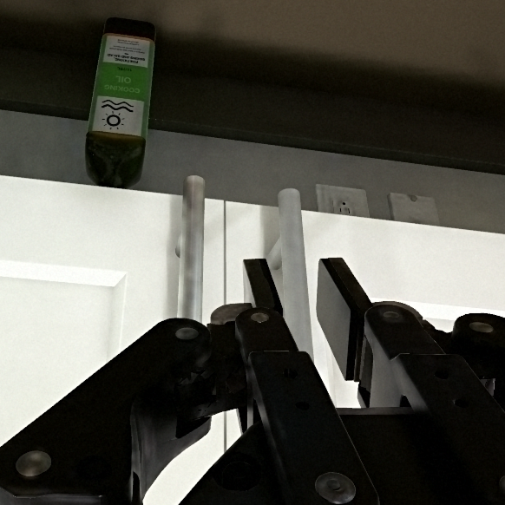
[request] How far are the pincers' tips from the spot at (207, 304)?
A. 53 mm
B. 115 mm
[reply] B. 115 mm
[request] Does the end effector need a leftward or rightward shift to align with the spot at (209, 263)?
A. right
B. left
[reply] B. left
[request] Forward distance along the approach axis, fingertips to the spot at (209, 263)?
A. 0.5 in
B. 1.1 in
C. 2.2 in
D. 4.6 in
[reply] D. 4.6 in
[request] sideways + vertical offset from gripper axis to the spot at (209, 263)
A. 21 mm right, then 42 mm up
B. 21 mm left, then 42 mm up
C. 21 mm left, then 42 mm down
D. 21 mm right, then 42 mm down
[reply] C. 21 mm left, then 42 mm down
